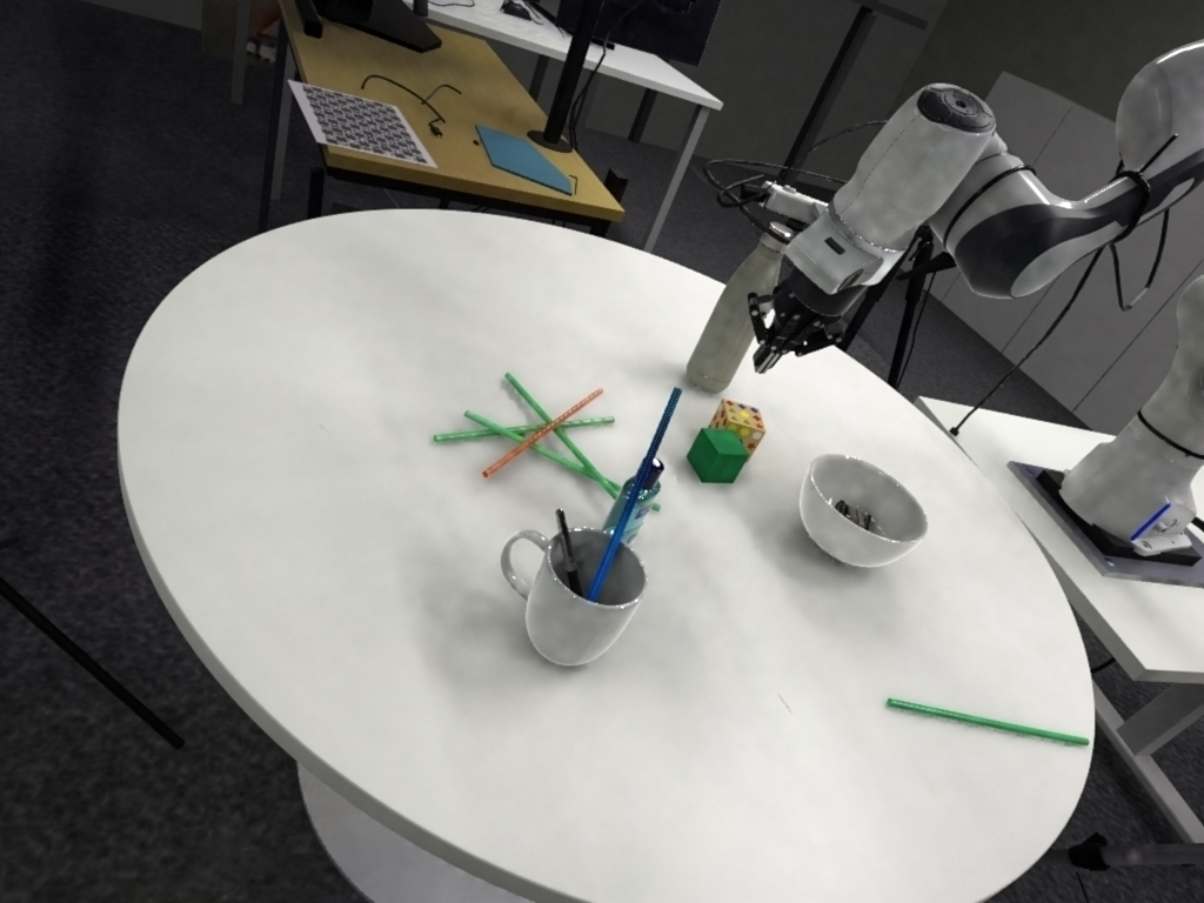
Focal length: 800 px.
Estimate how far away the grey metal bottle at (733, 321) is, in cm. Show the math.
Physical size ≈ 22.2 cm
Edges: (701, 390), (769, 248)
Size in pixels = √((769 − 701)² + (390 − 248)²) = 157 px
Depth = focal length × physical size ÷ size in pixels = 800 × 22.2 ÷ 157 = 113.1 cm
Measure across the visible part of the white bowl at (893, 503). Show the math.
Physical size ≈ 14.1 cm
Edges: (805, 476), (907, 552)
Size in pixels = √((907 − 805)² + (552 − 476)²) = 127 px
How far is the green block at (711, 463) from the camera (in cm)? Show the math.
Physical size ≈ 8.0 cm
Edges: (701, 482), (732, 430)
Size in pixels = √((732 − 701)² + (482 − 430)²) = 61 px
Depth = focal length × physical size ÷ size in pixels = 800 × 8.0 ÷ 61 = 104.9 cm
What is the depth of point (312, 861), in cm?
120.0
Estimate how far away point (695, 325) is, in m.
1.350
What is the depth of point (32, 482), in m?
1.541
